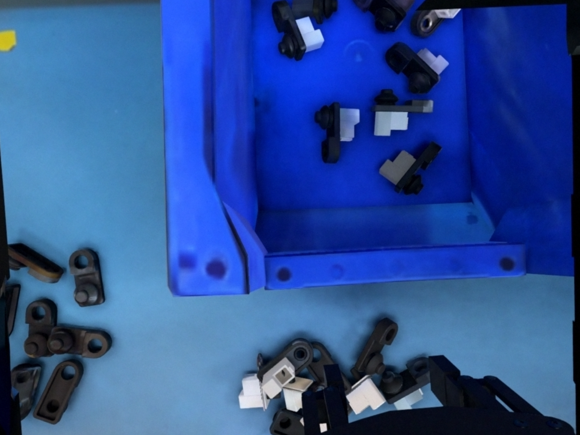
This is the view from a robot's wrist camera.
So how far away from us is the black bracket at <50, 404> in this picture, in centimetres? 30.5 cm
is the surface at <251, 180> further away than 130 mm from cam yes
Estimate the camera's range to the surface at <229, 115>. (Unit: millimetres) 191 mm
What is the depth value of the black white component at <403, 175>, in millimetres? 289 mm
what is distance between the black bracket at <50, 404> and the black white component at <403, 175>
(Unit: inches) 13.1 in
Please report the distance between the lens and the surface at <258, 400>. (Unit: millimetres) 297 mm
